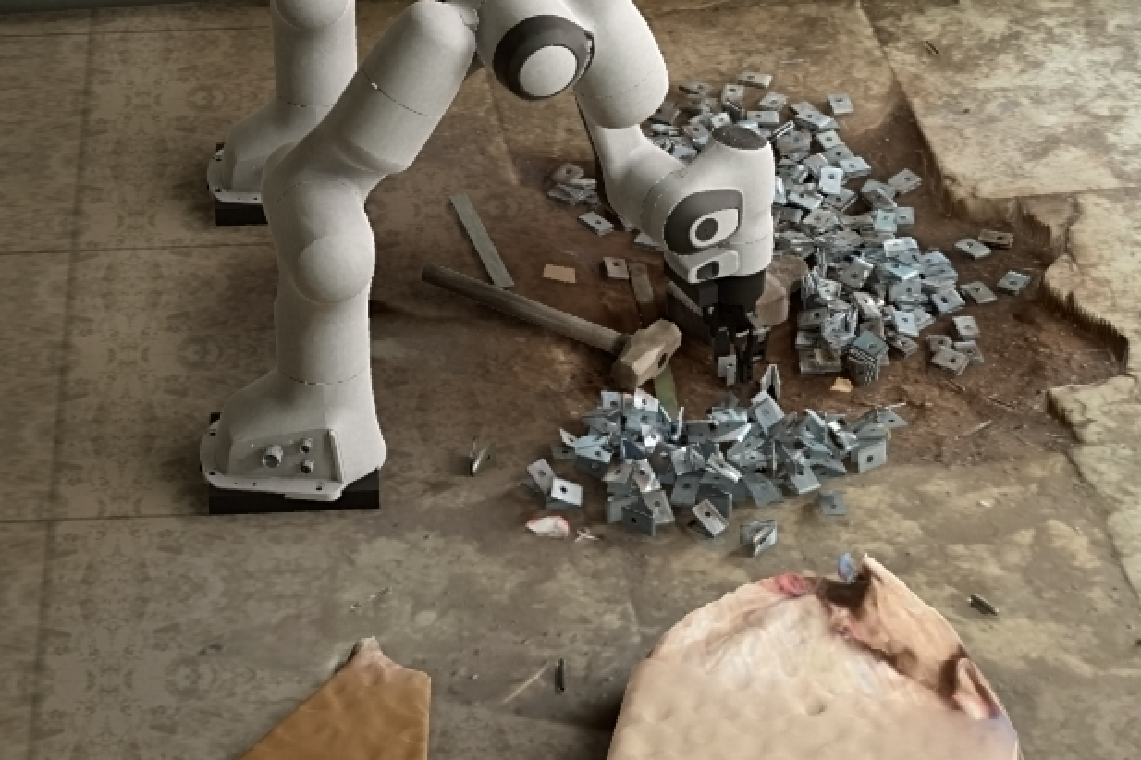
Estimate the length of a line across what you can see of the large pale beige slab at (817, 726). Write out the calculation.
True size ≈ 42.2 cm
Opposite edges: (621, 703), (1016, 751)
Size in the image = sqrt((1016 - 621)^2 + (751 - 703)^2) = 398 px
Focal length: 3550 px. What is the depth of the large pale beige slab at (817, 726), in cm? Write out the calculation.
Distance from the camera = focal length * true size / size in the image = 3550 * 42.2 / 398 = 376.4 cm
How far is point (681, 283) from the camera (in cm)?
437.0
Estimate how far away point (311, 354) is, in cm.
414.1
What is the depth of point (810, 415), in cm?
427.7
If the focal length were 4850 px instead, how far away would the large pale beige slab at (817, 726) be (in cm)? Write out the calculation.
Distance from the camera = focal length * true size / size in the image = 4850 * 42.2 / 398 = 514.2 cm
